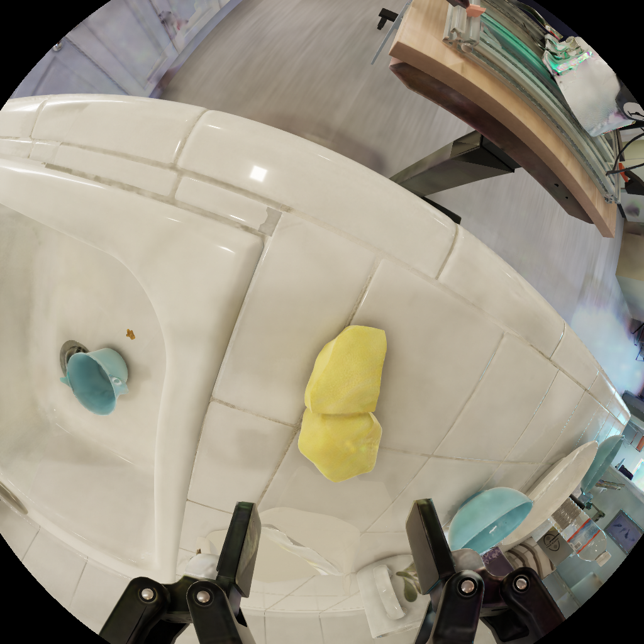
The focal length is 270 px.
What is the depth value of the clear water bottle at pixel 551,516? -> About 10.5 inches.
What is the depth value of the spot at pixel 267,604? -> About 9.9 inches.
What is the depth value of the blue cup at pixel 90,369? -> About 11.6 inches.
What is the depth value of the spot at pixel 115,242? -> About 4.2 inches.
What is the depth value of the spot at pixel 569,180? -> About 10.7 inches.
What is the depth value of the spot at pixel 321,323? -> About 5.4 inches.
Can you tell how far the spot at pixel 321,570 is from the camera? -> Somewhere near 8.0 inches.
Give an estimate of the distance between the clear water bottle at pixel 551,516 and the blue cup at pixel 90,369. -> They're about 33.3 inches apart.
